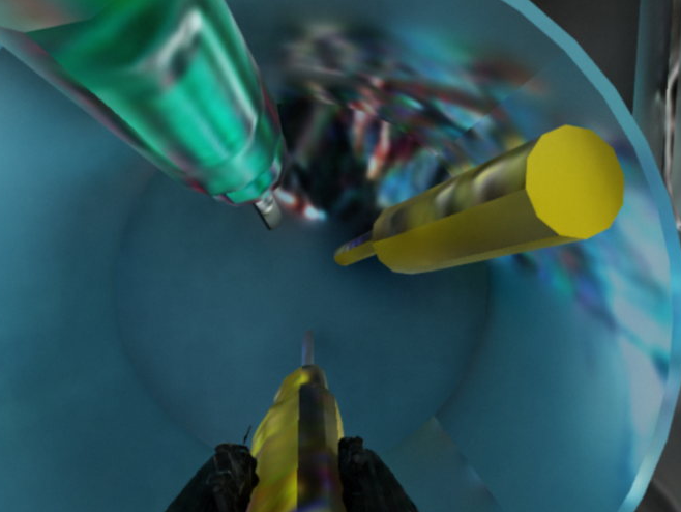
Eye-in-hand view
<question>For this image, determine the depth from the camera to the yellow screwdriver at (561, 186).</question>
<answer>It's about 0.103 m away.</answer>
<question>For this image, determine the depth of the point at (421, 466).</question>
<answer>It's about 0.183 m away.</answer>
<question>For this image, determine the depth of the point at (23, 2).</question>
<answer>It's about 0.072 m away.</answer>
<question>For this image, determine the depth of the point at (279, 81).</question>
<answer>It's about 0.185 m away.</answer>
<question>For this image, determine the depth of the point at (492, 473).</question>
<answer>It's about 0.149 m away.</answer>
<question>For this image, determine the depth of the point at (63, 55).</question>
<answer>It's about 0.077 m away.</answer>
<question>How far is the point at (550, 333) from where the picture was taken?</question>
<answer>It's 0.154 m away.</answer>
